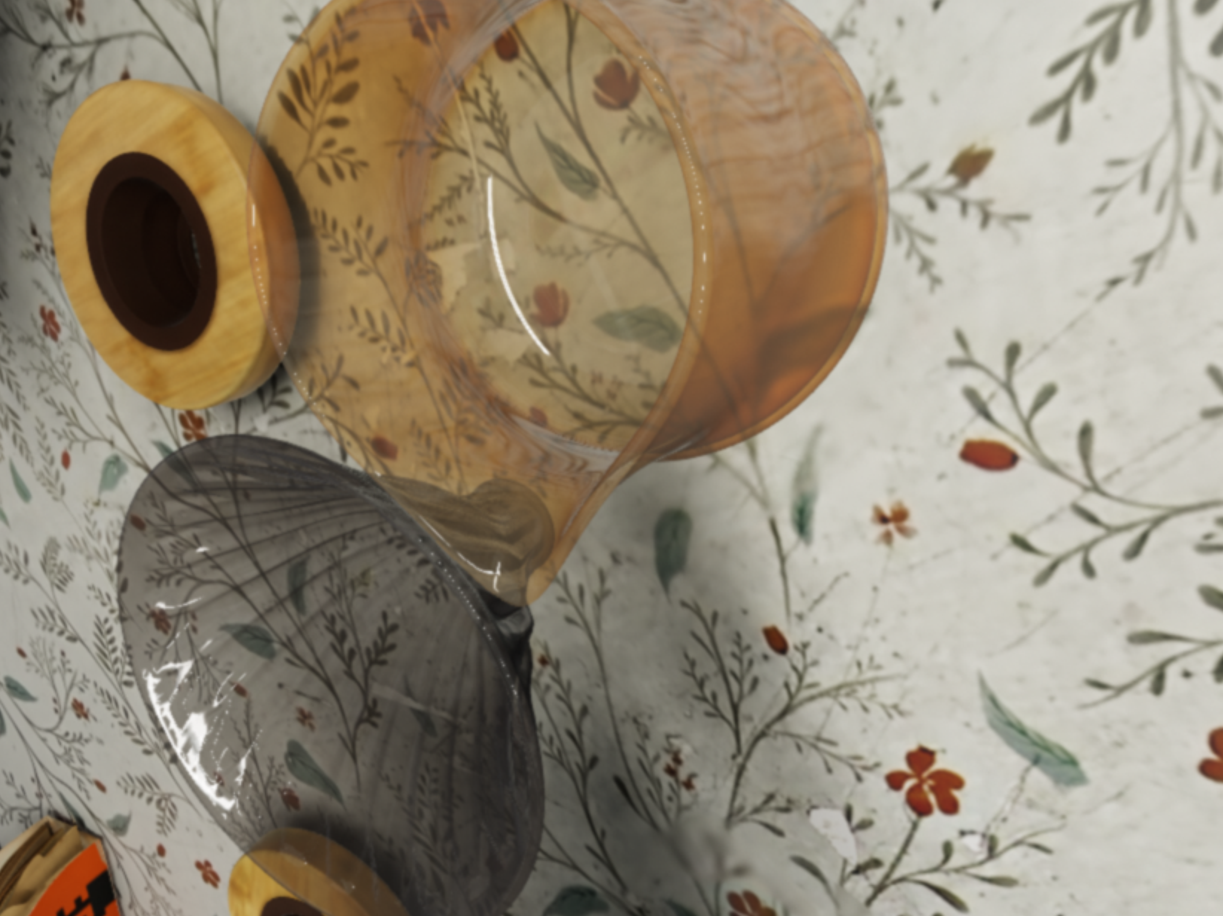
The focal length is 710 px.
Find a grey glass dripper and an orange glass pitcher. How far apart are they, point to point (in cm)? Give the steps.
Grey glass dripper: at (405, 711), depth: about 18.1 cm
Orange glass pitcher: at (592, 229), depth: about 17.7 cm
Offset across the image: about 13.2 cm
Depth offset = 18.1 - 17.7 = 0.4 cm
Total distance = sqrt(offset across the image^2 + depth offset^2) = sqrt(13.2^2 + 0.4^2) = 13.2 cm
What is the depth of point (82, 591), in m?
0.343
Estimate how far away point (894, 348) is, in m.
0.156
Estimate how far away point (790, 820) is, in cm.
19.7
